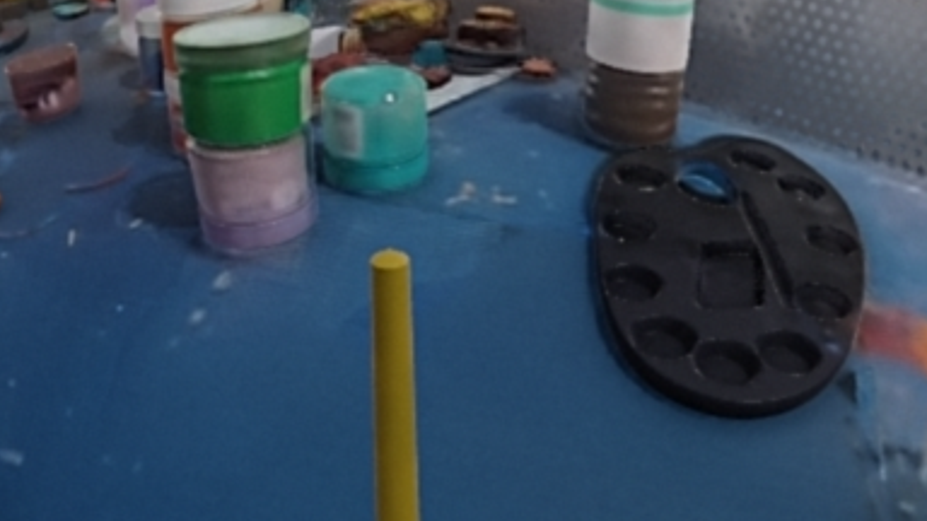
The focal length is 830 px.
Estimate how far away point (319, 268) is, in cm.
39.0
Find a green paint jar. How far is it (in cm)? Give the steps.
Pixel: (235, 112)
Endpoints: (181, 112), (311, 95)
Size in pixels = √((311 − 181)² + (112 − 95)²) = 131 px
Actual size ≈ 6.1 cm
Distance from the camera = focal length × actual size ÷ size in pixels = 830 × 6.1 ÷ 131 = 38.6 cm
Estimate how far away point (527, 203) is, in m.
0.44
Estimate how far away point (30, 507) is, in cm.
26.7
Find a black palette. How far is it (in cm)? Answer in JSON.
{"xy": [747, 331], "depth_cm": 32.2}
